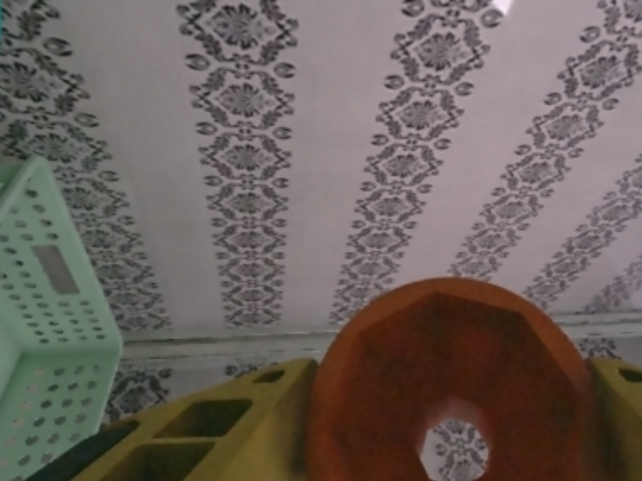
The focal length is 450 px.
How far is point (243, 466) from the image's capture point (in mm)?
69

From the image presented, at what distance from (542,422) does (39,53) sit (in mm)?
339

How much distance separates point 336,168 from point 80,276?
0.23m

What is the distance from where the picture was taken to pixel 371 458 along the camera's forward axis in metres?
0.10

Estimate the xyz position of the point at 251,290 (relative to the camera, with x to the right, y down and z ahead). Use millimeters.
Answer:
(-67, 50, 569)

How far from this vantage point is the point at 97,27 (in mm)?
287

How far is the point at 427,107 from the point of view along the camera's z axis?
13.05 inches

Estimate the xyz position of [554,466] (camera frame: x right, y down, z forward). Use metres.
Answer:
(0.045, 0.041, 0.082)

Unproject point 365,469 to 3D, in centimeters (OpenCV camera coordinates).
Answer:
(1.1, 4.4, 9.4)

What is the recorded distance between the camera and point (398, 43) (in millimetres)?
285

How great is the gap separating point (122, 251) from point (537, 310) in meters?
0.46

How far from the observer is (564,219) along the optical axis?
1.519 feet

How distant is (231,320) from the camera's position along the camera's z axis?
635 millimetres

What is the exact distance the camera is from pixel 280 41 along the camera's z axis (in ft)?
0.95

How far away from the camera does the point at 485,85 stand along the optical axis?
312 millimetres
